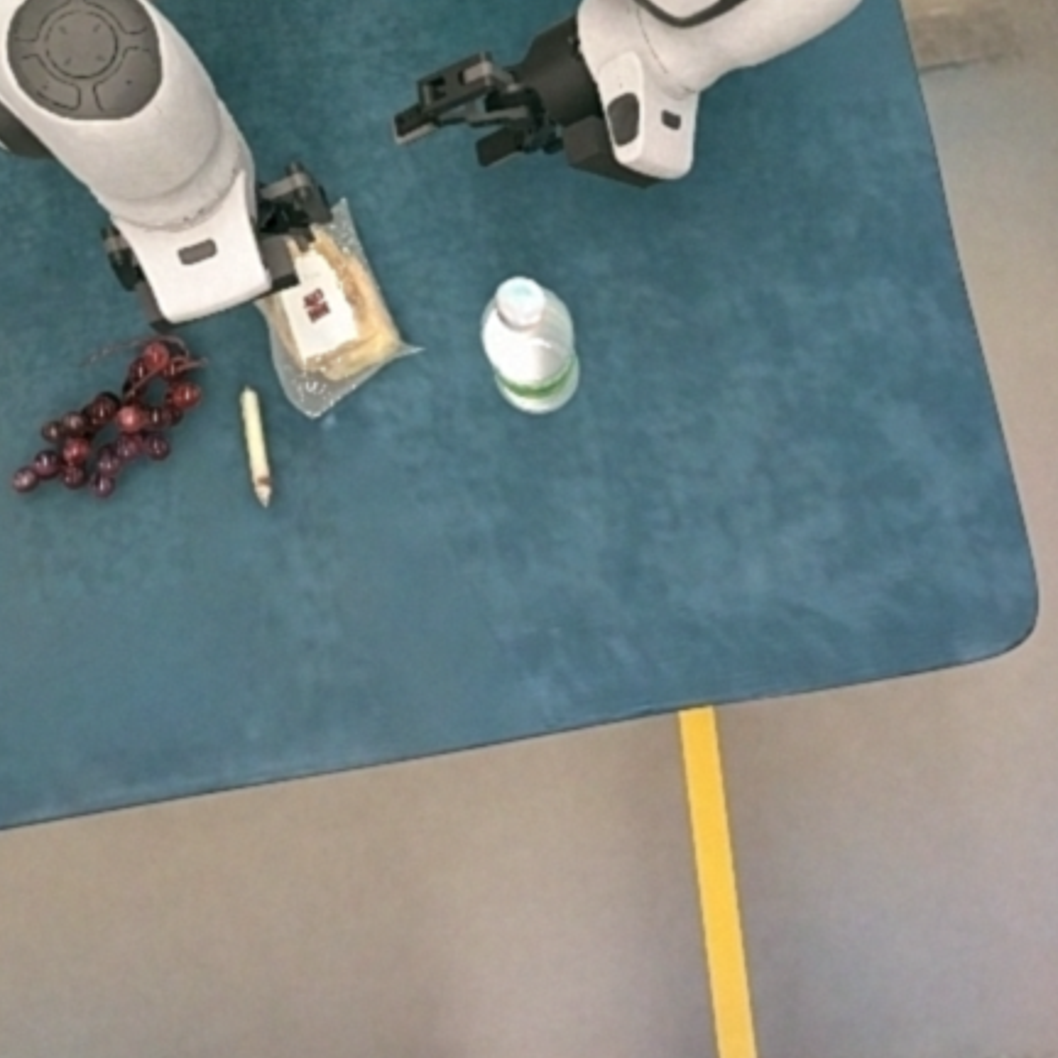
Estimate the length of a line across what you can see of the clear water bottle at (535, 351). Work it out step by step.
True span ≈ 5.8 cm
Edge pixels: (490, 363), (572, 342)
Span in the image = √((572 - 490)² + (363 - 342)²) = 85 px
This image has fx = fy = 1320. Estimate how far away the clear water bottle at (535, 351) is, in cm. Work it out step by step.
Distance = focal length · true span / span in the image = 1320 · 5.8 / 85 = 90.1 cm
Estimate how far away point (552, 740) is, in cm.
172.9
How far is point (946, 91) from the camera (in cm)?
189.0
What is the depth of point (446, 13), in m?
1.101
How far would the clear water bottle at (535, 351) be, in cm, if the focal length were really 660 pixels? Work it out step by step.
Distance = focal length · true span / span in the image = 660 · 5.8 / 85 = 45.0 cm
